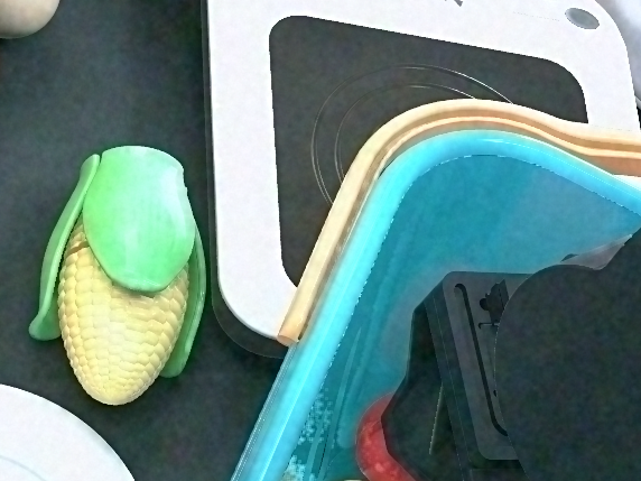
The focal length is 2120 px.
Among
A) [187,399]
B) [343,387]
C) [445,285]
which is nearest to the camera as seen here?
[445,285]

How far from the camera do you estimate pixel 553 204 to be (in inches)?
22.73

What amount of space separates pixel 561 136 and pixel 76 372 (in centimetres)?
15.6

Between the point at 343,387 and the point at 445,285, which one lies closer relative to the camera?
the point at 445,285

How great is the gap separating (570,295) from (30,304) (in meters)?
0.29

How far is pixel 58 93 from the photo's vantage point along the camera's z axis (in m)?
0.69

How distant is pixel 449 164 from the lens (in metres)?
0.56

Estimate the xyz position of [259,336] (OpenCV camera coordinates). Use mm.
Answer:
(-18, 29, 627)

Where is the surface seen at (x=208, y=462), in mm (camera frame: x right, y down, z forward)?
(-33, 67, 634)

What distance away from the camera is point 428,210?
572 millimetres

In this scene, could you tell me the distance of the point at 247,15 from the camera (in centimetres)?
69.1

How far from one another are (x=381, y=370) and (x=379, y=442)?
3.3 cm

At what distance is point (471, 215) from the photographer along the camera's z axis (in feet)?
1.91

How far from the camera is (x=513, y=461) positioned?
499 millimetres

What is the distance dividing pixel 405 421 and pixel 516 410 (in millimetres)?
167

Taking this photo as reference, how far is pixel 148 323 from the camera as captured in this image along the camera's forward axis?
2.003 feet

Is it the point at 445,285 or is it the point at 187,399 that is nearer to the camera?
the point at 445,285
